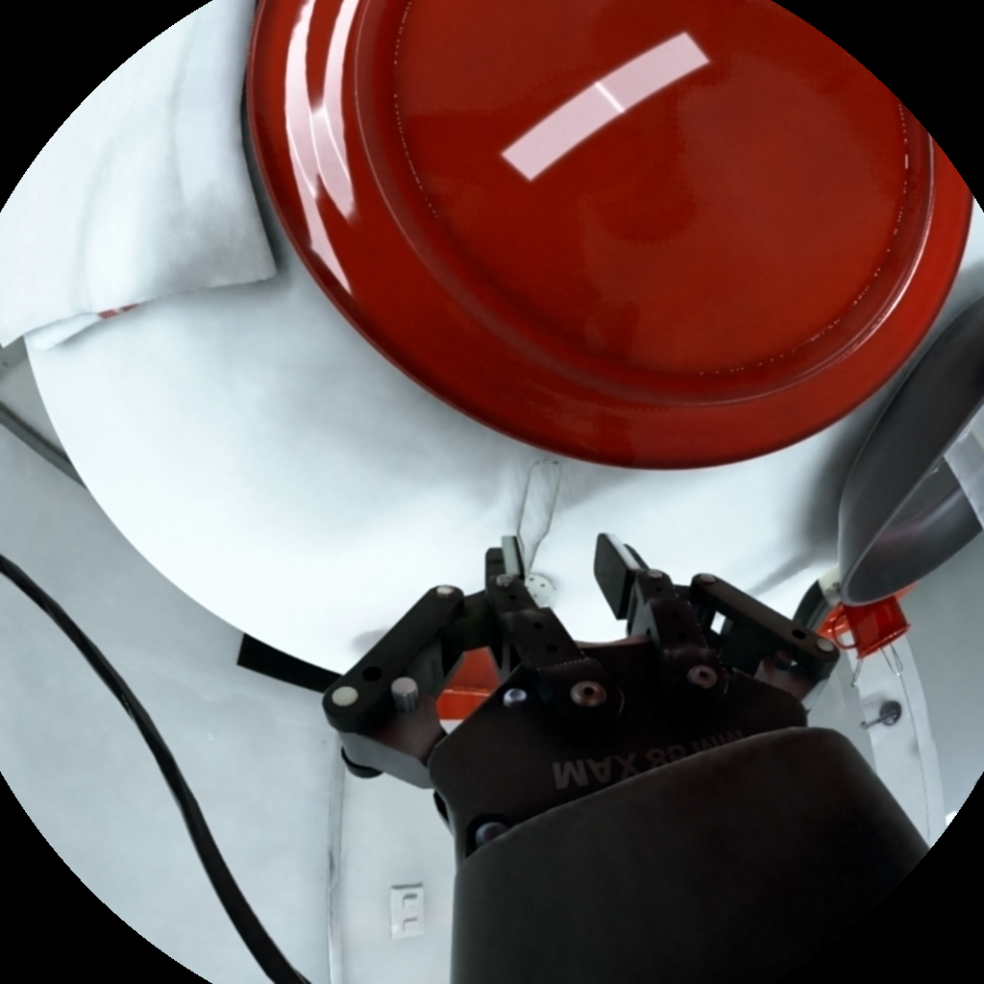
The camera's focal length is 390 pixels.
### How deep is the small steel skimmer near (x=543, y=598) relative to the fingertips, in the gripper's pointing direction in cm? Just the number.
7.8

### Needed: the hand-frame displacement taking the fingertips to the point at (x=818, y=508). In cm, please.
right by 20.7, up by 0.2, forward by 4.2

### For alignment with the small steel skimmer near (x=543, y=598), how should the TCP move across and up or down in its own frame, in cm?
right by 1.0, down by 7.2

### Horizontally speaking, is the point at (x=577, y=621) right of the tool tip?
Yes.

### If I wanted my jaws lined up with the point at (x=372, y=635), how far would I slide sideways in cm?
left by 13.9

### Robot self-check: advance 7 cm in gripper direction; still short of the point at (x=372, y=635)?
Yes.

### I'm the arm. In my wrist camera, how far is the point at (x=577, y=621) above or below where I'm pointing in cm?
down by 12.5

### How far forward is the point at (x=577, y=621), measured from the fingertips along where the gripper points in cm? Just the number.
12.0

